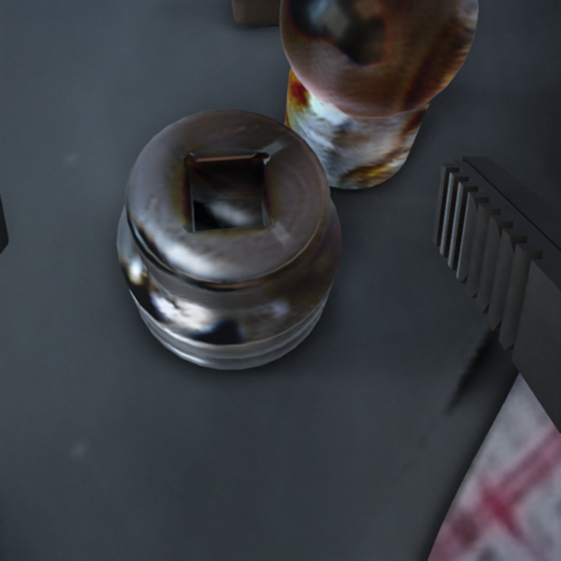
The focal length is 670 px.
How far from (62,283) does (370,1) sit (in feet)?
0.281

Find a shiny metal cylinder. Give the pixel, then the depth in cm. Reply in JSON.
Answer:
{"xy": [201, 283], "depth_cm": 10.7}

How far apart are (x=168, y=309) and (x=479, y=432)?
6.9cm

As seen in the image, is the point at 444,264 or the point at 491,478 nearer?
the point at 491,478

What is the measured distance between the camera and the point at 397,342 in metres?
0.145

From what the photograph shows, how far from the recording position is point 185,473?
13.3 centimetres

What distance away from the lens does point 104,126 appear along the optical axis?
6.34 inches

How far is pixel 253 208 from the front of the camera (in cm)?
13.0

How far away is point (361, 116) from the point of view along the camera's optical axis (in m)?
0.129

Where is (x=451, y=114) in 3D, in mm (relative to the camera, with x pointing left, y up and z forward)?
(-43, 42, 168)

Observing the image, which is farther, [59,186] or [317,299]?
[59,186]

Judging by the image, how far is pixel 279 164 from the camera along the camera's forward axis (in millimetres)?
115

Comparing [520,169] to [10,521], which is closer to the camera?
[10,521]

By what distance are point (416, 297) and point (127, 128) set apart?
79mm

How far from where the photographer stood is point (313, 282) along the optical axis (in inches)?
4.81

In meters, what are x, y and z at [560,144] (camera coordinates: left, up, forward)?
(-0.069, 0.034, 0.166)

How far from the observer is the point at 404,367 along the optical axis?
0.469ft
